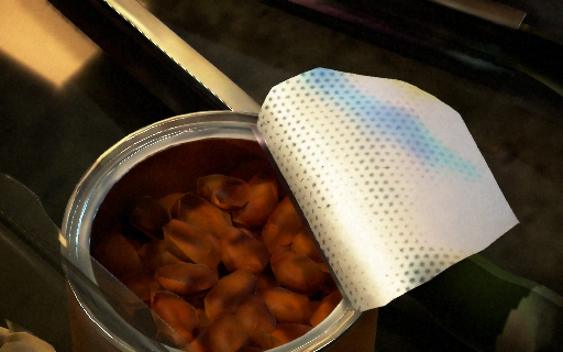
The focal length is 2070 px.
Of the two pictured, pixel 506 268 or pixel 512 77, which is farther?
pixel 512 77

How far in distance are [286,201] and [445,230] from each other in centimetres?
5.7

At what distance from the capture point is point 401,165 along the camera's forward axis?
1.778 ft

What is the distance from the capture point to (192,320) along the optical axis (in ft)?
1.798

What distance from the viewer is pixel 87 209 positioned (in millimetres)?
547

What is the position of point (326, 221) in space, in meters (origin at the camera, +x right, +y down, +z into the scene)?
(0.012, 0.012, 0.539)

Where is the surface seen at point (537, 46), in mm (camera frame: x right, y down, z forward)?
(78, -40, 634)

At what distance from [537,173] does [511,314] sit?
83 millimetres

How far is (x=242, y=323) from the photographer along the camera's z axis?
0.546m

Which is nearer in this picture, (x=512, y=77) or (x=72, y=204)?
(x=72, y=204)

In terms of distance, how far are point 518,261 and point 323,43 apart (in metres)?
0.102

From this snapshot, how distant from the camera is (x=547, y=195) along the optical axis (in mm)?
629

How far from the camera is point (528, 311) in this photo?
0.559m

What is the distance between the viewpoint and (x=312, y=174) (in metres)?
0.546

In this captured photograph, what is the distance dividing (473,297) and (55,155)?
5.68 inches

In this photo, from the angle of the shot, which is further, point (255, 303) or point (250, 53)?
point (250, 53)

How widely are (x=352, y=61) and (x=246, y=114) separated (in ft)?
0.338

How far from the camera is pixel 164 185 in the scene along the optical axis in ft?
1.915

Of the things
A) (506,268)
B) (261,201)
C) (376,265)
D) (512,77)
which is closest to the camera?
(376,265)

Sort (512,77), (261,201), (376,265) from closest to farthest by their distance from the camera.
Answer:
(376,265) → (261,201) → (512,77)

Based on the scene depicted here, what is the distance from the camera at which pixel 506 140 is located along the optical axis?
0.642 meters

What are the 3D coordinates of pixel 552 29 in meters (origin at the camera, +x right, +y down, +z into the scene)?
(0.086, -0.047, 0.660)
